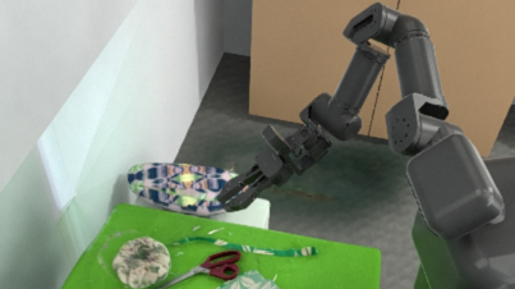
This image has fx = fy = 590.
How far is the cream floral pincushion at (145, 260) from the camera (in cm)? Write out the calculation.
Real span ~ 12.5 cm
Edge pixels: (113, 270), (168, 254)
Apparent span = sqrt((168 - 113)**2 + (270 - 254)**2) = 57 px
Distance from the camera = focal length * real span / apparent span = 590 * 12.5 / 57 = 129.4 cm
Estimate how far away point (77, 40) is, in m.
1.55
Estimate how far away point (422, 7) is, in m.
2.39
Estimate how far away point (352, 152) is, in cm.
287.8
